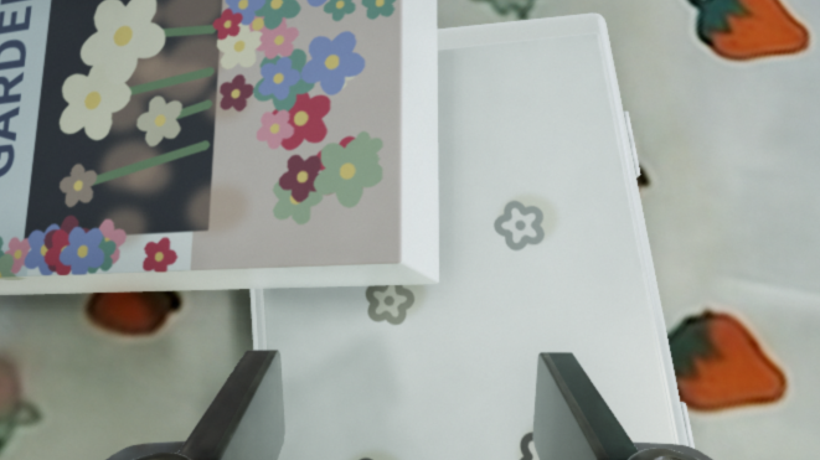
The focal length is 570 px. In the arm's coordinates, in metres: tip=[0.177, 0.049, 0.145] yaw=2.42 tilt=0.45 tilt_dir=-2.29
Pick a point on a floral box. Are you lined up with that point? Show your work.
Floral box: pixel (170, 84)
Where the gripper would land: (409, 379)
Gap right in the image ≈ -0.063 m
Gap up in the image ≈ 0.076 m
Image right, in the arm's axes = (cos(yaw), sin(yaw)) = (cos(2.42), sin(2.42)) = (-0.751, 0.661)
Image up, in the arm's axes = (-sin(yaw), cos(yaw)) = (-0.661, -0.751)
Move = gap right · image right + gap up · image up = -0.063 · (-0.751, 0.661) + 0.076 · (-0.661, -0.751) = (-0.003, -0.099) m
Goal = tip + move = (0.177, 0.049) + (-0.003, -0.099) = (0.174, -0.050) m
Distance to move = √((-0.003)² + (-0.099)²) = 0.099 m
Lined up (within 0.02 m)? 0.099 ≥ 0.02, so no
